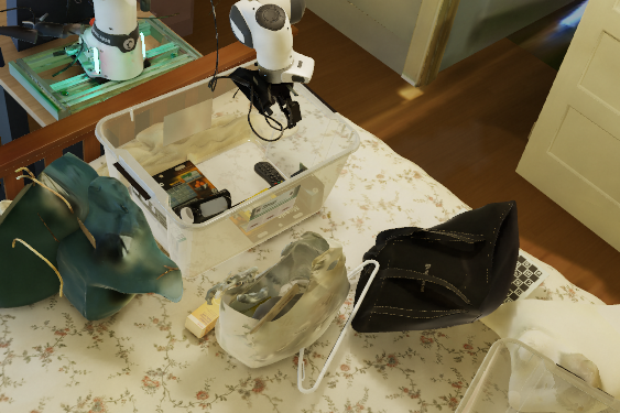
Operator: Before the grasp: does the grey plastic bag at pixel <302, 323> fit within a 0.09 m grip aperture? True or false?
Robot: False
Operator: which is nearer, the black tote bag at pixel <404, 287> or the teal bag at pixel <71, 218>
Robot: The teal bag
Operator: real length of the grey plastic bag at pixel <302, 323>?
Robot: About 0.33 m
